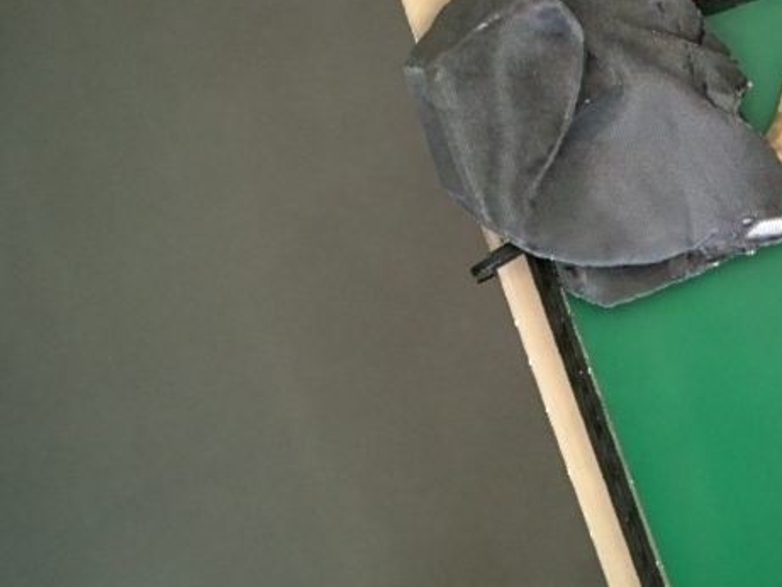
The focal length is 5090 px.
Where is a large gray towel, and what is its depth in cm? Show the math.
Position in the image: (650, 170)
Edge pixels: (436, 166), (731, 50)
Apparent size = √((731 − 436)² + (166 − 50)²) = 317 px
Physical size ≈ 27.7 cm
Depth = focal length × physical size / apparent size = 5090 × 27.7 / 317 = 444.8 cm
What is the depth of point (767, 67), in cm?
450.3
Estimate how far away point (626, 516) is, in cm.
444.9
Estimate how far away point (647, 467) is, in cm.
446.4
